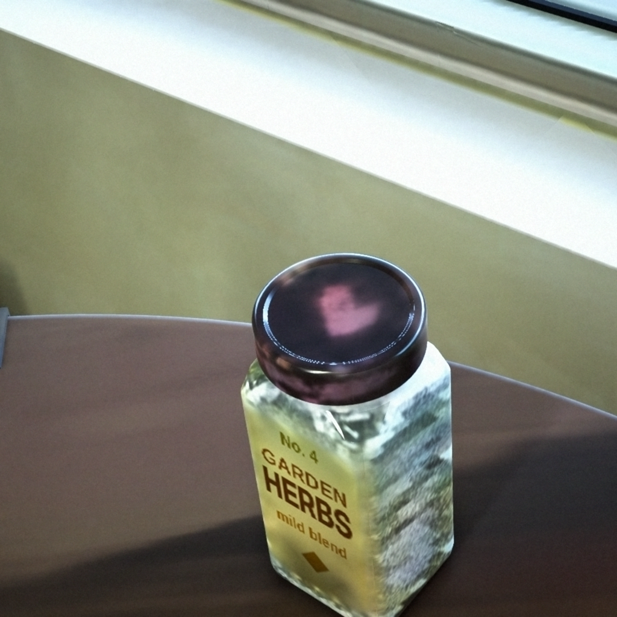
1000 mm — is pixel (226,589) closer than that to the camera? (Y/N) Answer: Y.
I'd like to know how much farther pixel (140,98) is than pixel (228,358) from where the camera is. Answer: About 517 mm.
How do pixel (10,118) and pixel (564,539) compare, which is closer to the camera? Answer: Pixel (564,539).
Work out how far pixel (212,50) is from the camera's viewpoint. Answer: About 987 mm.
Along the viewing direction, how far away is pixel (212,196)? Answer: About 1004 mm.
